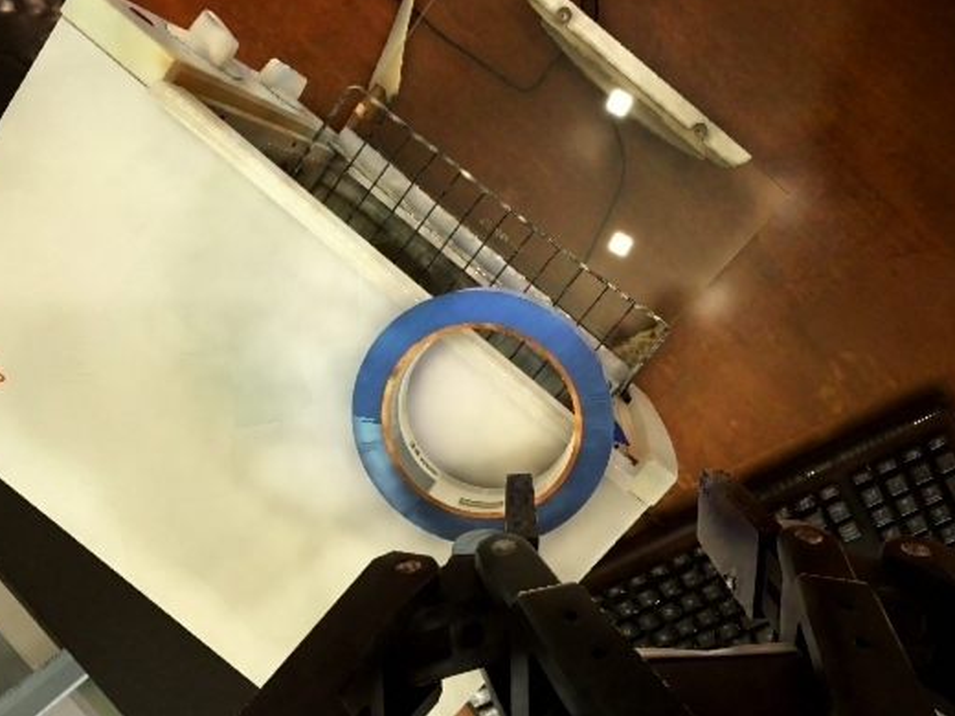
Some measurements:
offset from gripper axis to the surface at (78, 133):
22.1 centimetres to the left, 12.3 centimetres up
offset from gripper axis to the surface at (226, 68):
17.5 centimetres to the left, 16.5 centimetres up
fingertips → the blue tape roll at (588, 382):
7.4 centimetres
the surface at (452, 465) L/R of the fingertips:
left
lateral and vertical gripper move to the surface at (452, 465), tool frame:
5.4 centimetres to the left, 2.9 centimetres down
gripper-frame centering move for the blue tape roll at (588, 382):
0.4 centimetres to the right, 1.8 centimetres up
